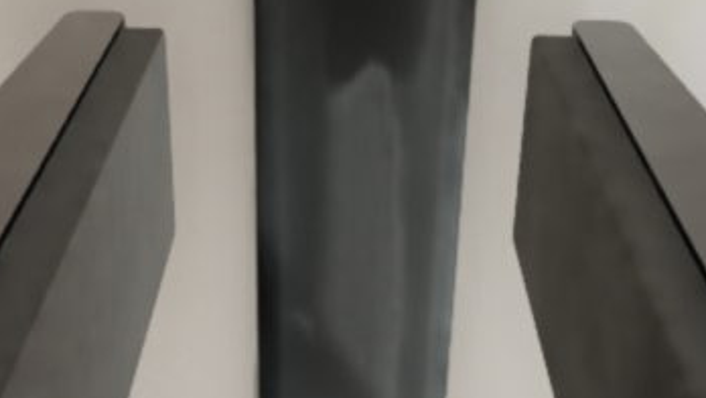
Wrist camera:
For this image, determine the depth of point x=153, y=238.
80 millimeters
What distance separates the flat strap located at x=331, y=100 from the camera?
112 millimeters
point x=283, y=112 further from lens than point x=579, y=340
yes
